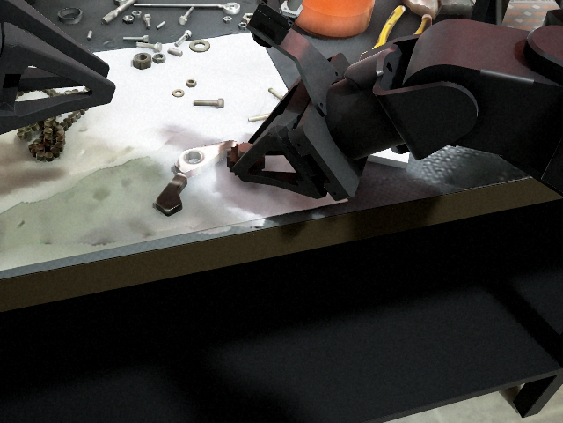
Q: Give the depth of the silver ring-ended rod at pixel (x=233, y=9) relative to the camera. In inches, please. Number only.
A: 27
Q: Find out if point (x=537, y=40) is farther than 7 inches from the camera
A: Yep
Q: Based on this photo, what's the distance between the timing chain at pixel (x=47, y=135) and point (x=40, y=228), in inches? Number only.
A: 4
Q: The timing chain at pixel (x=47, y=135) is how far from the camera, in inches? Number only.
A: 20
